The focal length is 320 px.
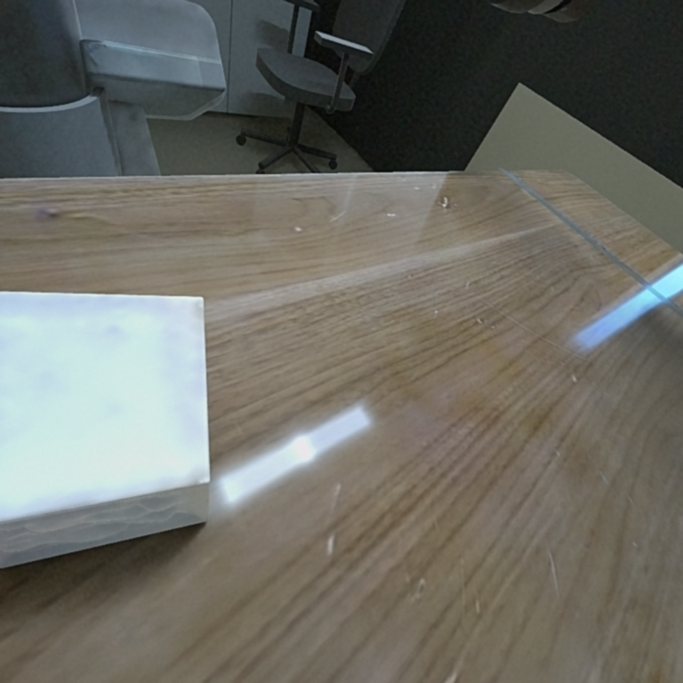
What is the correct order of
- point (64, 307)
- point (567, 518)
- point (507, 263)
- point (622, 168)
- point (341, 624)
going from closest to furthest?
point (64, 307) → point (341, 624) → point (567, 518) → point (507, 263) → point (622, 168)

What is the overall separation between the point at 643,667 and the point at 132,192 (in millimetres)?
321

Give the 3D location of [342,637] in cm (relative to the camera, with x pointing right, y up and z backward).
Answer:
(0.0, -9.2, -10.0)

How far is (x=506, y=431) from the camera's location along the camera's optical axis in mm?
170

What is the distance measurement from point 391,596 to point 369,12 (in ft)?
7.145

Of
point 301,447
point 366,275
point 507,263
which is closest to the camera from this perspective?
point 301,447

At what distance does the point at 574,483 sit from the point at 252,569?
0.523ft

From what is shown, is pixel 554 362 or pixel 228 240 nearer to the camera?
pixel 228 240

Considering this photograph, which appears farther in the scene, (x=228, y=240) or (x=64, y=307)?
(x=228, y=240)

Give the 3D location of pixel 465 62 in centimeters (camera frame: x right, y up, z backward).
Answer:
(64.0, 143.8, -166.4)

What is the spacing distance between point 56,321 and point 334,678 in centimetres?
12.3

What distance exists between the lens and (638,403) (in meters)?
0.223

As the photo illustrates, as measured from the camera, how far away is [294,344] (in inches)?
6.26

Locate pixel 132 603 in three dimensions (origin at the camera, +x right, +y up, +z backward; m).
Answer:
(-0.058, -0.073, -0.090)

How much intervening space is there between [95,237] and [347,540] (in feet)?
0.586

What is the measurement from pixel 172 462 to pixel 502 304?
239 mm

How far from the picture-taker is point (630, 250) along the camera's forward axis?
16.19 inches

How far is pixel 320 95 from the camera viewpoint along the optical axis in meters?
1.552

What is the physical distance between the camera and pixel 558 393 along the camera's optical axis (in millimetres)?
202

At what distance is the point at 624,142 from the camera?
1304mm

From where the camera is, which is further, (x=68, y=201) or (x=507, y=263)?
(x=507, y=263)

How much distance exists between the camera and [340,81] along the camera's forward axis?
147.6 cm

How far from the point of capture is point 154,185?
19.4cm
